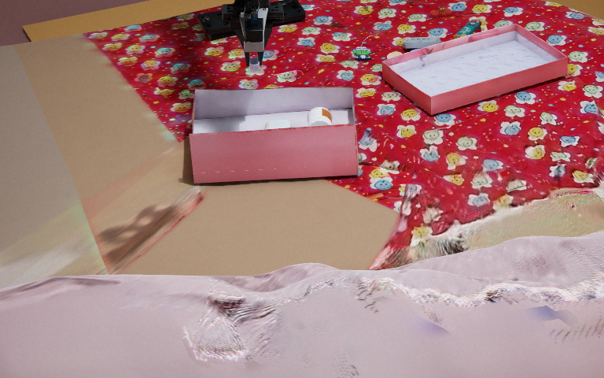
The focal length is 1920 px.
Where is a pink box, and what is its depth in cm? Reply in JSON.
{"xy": [252, 151], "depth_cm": 316.7}
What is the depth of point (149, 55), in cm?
360.1
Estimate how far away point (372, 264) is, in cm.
300.7
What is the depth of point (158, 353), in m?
2.56
